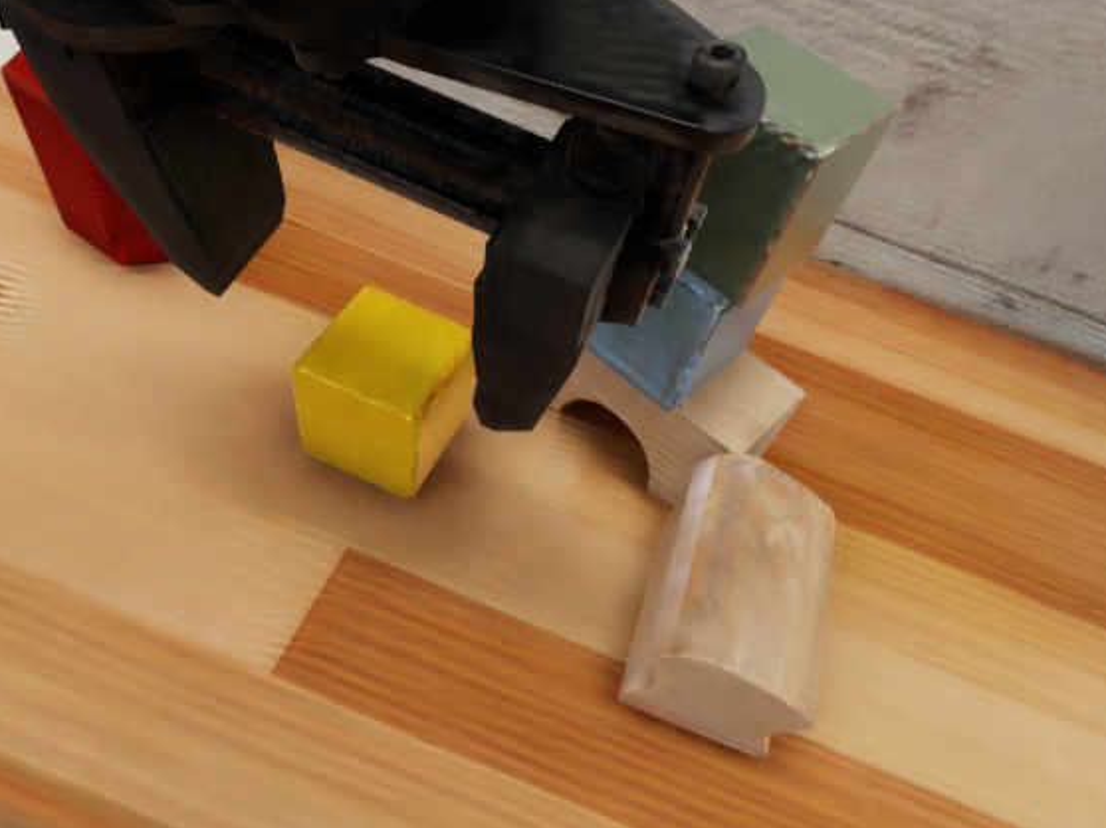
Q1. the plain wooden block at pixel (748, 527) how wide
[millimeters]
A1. Maybe 37 mm.

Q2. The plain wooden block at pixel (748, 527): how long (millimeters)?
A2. I make the plain wooden block at pixel (748, 527) about 56 mm.

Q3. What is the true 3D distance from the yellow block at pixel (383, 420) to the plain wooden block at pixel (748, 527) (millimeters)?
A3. Just about 75 mm.

